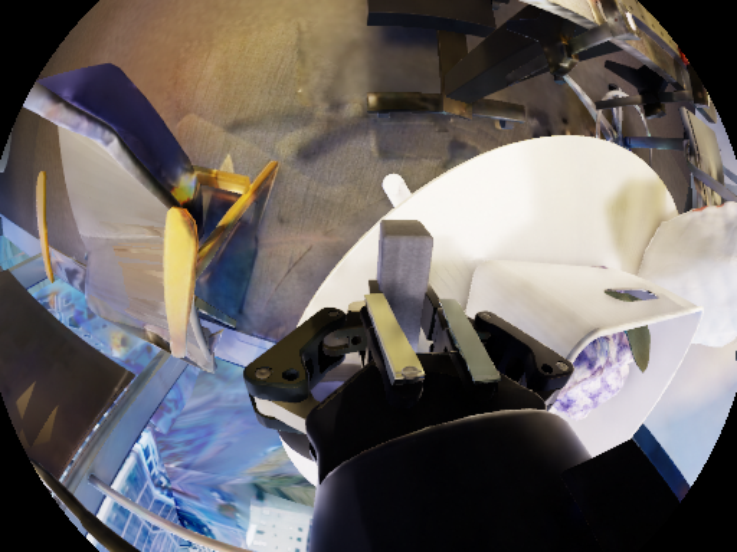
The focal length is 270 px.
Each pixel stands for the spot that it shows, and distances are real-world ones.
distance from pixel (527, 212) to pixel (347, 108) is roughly 83 centimeters
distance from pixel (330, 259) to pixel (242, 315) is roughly 50 centimeters
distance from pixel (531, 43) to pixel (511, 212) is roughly 34 centimeters
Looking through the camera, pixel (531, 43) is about 26 centimeters away.
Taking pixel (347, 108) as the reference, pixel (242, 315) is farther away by 29 centimeters.
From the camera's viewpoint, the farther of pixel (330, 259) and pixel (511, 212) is pixel (330, 259).
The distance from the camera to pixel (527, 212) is 25 centimeters.
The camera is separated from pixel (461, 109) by 74 centimeters.
